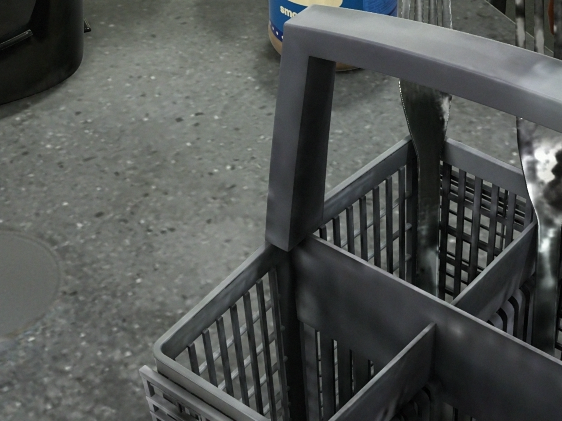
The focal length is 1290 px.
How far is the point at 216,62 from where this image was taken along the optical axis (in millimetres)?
742

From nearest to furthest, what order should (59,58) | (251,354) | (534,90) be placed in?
1. (534,90)
2. (251,354)
3. (59,58)

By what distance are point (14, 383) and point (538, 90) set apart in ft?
1.010

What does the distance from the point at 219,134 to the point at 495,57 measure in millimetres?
356

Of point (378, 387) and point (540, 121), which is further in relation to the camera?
point (378, 387)

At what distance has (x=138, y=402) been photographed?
1.785 ft

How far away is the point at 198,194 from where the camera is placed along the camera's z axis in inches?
25.58

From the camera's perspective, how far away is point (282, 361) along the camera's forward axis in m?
0.469

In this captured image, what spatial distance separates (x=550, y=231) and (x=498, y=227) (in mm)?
171

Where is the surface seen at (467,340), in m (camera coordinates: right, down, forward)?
(0.059, 0.042, 0.412)

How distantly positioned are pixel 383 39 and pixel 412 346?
0.105 m

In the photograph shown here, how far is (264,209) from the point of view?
0.638 m

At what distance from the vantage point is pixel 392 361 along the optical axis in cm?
40.6

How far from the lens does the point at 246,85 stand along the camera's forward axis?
0.722 m

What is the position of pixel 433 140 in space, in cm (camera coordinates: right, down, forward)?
(5.6, -2.6, 47.6)

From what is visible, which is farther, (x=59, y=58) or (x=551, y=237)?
(x=59, y=58)

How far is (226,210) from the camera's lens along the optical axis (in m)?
0.639
